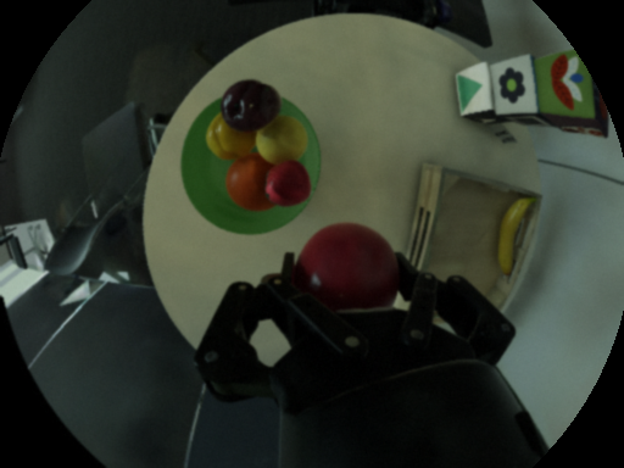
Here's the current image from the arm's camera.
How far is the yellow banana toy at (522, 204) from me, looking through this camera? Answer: 28.2cm or so.
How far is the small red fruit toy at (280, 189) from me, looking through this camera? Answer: 19.5cm or so.
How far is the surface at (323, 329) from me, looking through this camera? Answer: 7.7cm or so.
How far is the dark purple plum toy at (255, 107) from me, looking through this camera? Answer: 15.1cm or so.
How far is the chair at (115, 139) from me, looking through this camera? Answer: 60.6cm or so.
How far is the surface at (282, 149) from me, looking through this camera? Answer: 19.2cm or so.
